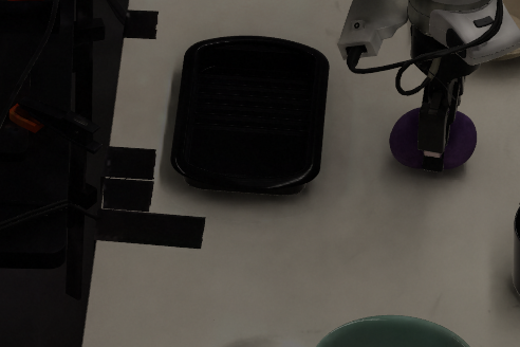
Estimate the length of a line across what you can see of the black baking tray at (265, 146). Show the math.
True size ≈ 15.4 cm
Opposite edges: (177, 107), (324, 121)
Size in pixels = √((324 - 177)² + (121 - 107)²) = 148 px
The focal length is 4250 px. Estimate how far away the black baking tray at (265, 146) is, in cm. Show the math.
Distance from the camera = focal length × true size / size in pixels = 4250 × 15.4 / 148 = 442.2 cm
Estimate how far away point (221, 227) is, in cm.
433.4
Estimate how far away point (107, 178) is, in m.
4.389
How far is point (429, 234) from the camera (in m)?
4.341
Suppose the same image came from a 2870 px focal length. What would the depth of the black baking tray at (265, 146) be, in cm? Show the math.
Distance from the camera = focal length × true size / size in pixels = 2870 × 15.4 / 148 = 298.6 cm
